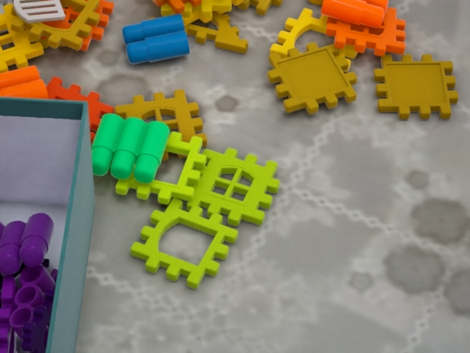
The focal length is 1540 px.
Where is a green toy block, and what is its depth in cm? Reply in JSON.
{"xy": [139, 145], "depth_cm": 97.0}
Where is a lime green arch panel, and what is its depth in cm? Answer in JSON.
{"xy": [152, 253], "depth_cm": 93.9}
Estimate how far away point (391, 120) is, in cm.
102.4
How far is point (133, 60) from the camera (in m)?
1.040
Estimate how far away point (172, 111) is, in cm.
101.6
